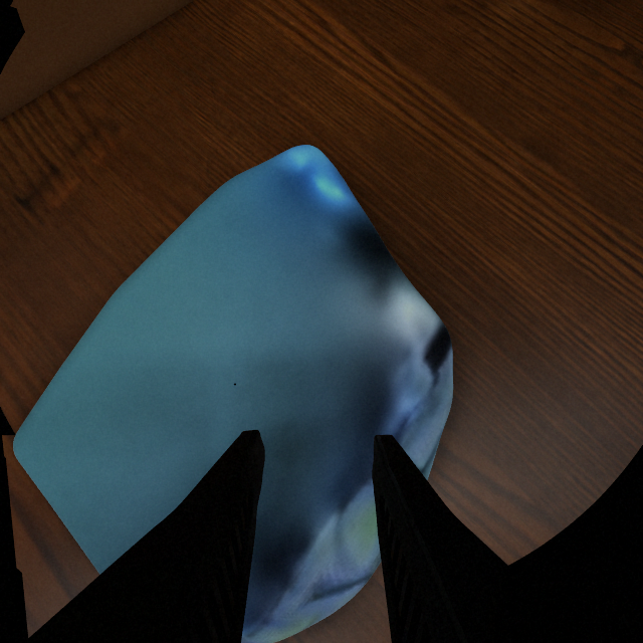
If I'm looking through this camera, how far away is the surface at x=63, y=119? 261 millimeters
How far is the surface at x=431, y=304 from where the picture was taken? 224 millimeters
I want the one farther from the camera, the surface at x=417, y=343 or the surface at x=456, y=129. The surface at x=456, y=129
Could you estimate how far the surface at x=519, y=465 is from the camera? 201 millimeters
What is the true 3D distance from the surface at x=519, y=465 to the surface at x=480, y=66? 256 millimeters
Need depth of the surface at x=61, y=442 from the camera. 190 millimeters
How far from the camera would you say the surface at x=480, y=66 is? 268 millimeters
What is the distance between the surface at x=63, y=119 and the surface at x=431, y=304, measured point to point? 267 millimeters
